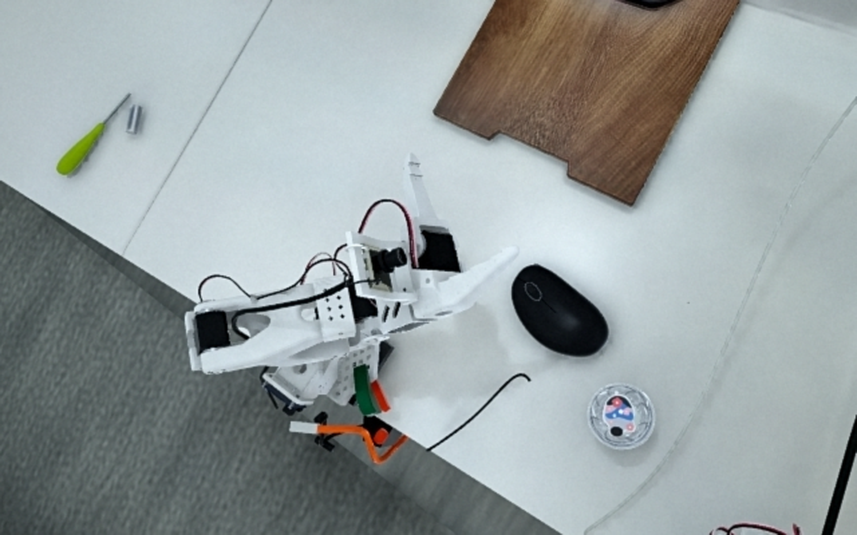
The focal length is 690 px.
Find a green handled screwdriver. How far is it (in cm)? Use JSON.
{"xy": [68, 159], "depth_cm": 90.3}
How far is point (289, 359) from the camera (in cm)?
62.1
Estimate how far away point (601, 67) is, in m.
0.762
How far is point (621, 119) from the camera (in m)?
0.745
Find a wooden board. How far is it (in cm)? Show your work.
Position in the image: (547, 96)
Edge pixels: (490, 9), (685, 107)
Apparent size = sqrt((685 - 490)**2 + (107 - 9)**2) = 218 px
Real size ~ 25.1 cm
Depth = focal length * real size / apparent size = 690 * 25.1 / 218 = 79.4 cm
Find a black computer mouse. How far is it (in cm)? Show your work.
Position in the image: (533, 293)
Edge pixels: (513, 280), (600, 350)
Apparent size = sqrt((600 - 513)**2 + (350 - 280)**2) = 112 px
Real size ~ 11.4 cm
Depth = focal length * real size / apparent size = 690 * 11.4 / 112 = 70.2 cm
